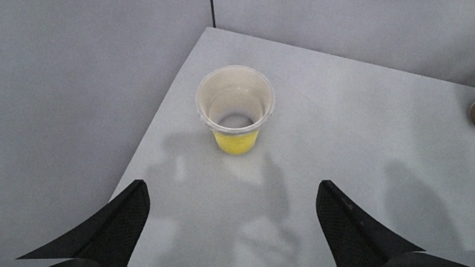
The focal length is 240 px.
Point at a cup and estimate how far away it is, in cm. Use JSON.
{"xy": [248, 93], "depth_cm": 25.5}
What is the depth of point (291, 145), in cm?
29.0
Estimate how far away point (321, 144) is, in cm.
29.0
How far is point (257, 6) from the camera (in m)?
0.340
